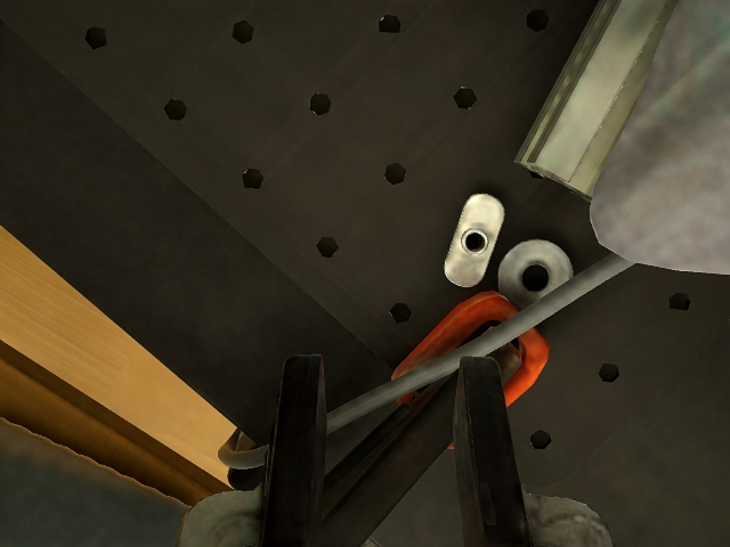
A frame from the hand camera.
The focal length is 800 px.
<question>Left/right offset of the surface at [134, 30] with respect to the end effector? Use centimeters.</question>
<answer>left 6.1 cm</answer>
<question>Is the surface at [562, 42] sitting left or right of the fingertips?</question>
<answer>right</answer>
<question>How far is the surface at [591, 122] from my fingertips? Use centimeters.</question>
<answer>roughly 7.6 cm</answer>
